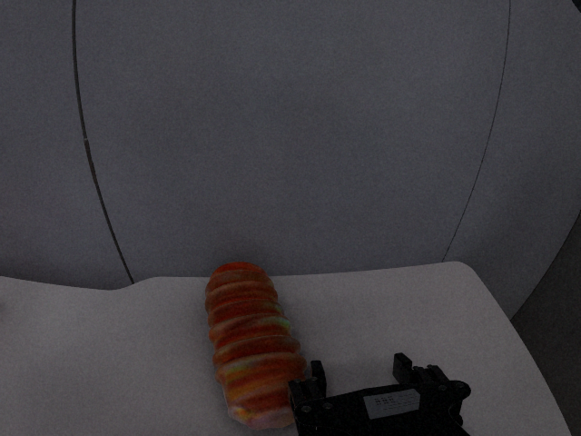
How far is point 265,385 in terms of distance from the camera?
0.14 meters

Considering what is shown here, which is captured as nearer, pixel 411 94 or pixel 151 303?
pixel 411 94

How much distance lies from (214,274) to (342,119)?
0.17m

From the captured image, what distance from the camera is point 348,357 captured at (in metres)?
0.20

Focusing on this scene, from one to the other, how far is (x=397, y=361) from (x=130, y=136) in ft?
0.87

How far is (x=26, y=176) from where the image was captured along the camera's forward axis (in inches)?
7.00

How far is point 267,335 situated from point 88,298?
0.690 feet

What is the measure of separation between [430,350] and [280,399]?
0.499 feet

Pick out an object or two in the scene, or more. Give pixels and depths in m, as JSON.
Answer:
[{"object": "orange ridged bread roll", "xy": [244, 328], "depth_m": 0.180}]

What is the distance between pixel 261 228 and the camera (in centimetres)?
24.6

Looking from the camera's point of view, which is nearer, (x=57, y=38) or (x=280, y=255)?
(x=57, y=38)

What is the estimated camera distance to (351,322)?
0.23 metres

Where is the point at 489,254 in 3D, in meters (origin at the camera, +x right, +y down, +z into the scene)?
(0.301, 0.056, 0.321)

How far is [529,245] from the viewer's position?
0.33 m

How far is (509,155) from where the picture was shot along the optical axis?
0.755 feet

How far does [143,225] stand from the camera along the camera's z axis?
0.23m

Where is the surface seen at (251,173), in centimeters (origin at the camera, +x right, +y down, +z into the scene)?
(-3.2, -3.7, 21.5)

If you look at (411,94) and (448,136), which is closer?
(411,94)
